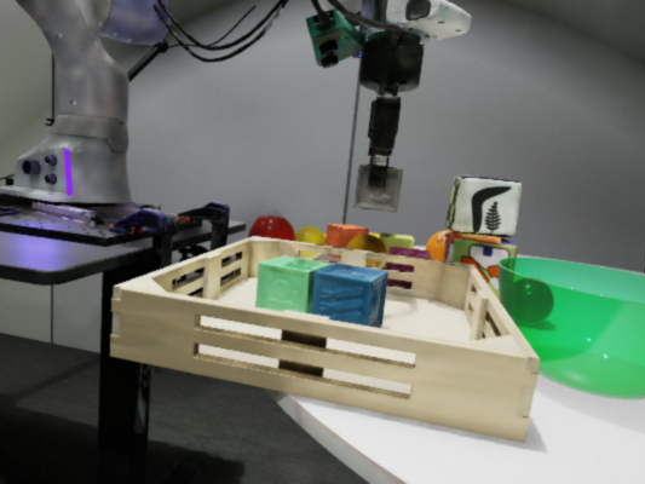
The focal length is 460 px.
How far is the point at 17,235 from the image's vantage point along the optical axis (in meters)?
0.623

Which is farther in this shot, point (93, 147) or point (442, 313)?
point (93, 147)

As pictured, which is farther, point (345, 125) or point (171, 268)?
point (345, 125)

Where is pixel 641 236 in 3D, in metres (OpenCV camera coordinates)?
(1.020, -0.017, 1.518)

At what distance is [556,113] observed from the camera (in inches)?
59.53

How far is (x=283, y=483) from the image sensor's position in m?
1.299

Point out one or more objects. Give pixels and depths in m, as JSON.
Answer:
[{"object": "tray", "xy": [451, 320], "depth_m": 0.496}, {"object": "gray block", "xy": [389, 194], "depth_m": 0.571}, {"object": "printed cube", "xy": [496, 200], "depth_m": 0.594}]

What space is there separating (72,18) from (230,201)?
108.2 cm

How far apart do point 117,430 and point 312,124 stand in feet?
3.887

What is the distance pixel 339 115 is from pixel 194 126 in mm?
558

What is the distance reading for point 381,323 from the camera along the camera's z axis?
0.448 meters

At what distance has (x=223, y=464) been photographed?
53.02 inches

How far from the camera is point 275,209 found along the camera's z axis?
171.6 cm

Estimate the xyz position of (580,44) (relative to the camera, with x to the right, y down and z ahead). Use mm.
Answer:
(804, -619, 1475)

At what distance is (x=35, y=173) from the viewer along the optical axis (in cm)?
73.4

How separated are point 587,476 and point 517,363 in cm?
6.5

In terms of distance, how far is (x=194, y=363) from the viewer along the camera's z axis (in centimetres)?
31.3

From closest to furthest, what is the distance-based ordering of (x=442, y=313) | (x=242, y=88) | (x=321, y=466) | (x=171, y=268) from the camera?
(x=171, y=268) → (x=442, y=313) → (x=321, y=466) → (x=242, y=88)
